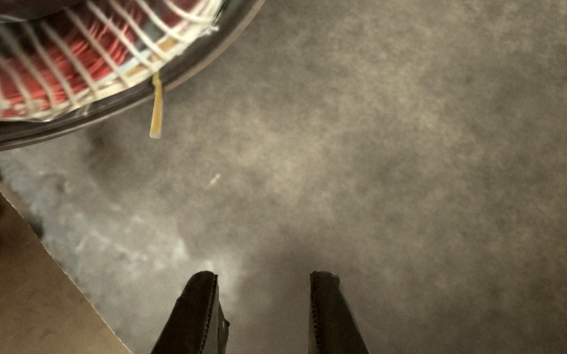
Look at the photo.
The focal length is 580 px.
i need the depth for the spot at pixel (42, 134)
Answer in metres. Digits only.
0.306
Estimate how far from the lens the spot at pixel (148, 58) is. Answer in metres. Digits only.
0.283
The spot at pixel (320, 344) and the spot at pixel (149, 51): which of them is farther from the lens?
spot at pixel (149, 51)
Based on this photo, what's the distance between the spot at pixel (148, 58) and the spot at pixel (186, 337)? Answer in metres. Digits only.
0.217
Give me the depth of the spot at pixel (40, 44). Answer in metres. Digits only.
0.278
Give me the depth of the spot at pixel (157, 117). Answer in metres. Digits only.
0.318
